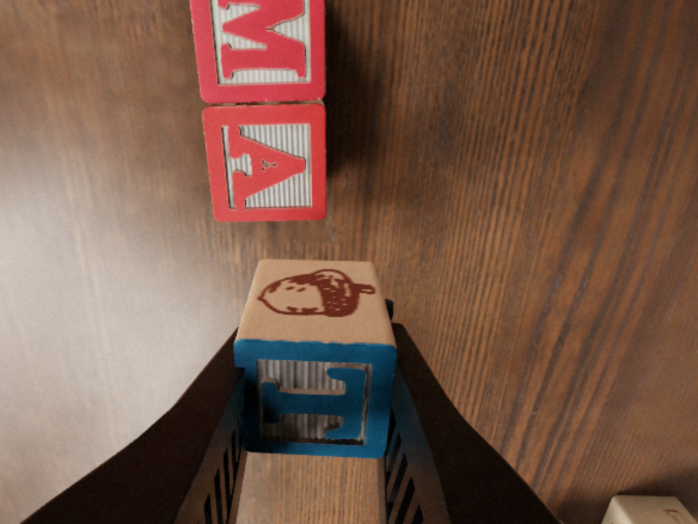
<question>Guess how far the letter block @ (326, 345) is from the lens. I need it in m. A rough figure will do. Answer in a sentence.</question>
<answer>The letter block @ (326, 345) sits 0.07m from the camera.</answer>
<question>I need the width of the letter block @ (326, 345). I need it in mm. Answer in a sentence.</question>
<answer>The true width of the letter block @ (326, 345) is 30mm.</answer>
